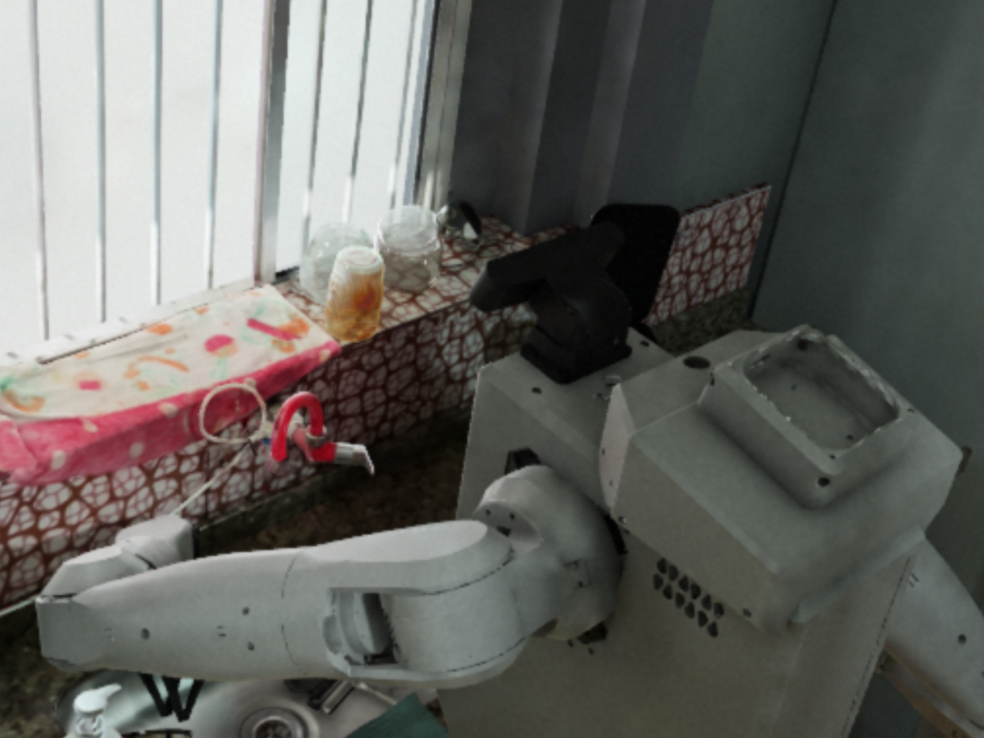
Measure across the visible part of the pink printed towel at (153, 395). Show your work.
Actual size ≈ 18.8 cm
Edge pixels: (134, 333), (172, 452)
Size in the image = √((172 - 134)² + (452 - 333)²) = 125 px
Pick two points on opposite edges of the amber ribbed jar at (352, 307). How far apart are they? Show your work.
Actual size ≈ 14.5 cm
Edge pixels: (349, 340), (360, 247)
Size in the image = √((360 - 349)² + (340 - 247)²) = 94 px
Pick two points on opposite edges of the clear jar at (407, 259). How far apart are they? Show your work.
Actual size ≈ 14.3 cm
Edge pixels: (407, 205), (407, 293)
Size in the image = 293 - 205 = 88 px
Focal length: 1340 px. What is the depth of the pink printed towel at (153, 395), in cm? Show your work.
Distance from the camera = focal length × actual size / size in the image = 1340 × 18.8 / 125 = 201.5 cm
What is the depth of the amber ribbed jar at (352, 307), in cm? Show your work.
Distance from the camera = focal length × actual size / size in the image = 1340 × 14.5 / 94 = 206.7 cm
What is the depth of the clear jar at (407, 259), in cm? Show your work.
Distance from the camera = focal length × actual size / size in the image = 1340 × 14.3 / 88 = 217.8 cm
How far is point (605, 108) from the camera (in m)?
2.303
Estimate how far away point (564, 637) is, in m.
1.202
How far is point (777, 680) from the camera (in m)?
1.062
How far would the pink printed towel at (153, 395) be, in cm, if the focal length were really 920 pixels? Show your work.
Distance from the camera = focal length × actual size / size in the image = 920 × 18.8 / 125 = 138.4 cm
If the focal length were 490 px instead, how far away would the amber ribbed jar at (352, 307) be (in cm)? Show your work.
Distance from the camera = focal length × actual size / size in the image = 490 × 14.5 / 94 = 75.6 cm
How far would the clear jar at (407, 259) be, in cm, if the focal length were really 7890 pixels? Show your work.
Distance from the camera = focal length × actual size / size in the image = 7890 × 14.3 / 88 = 1282.1 cm
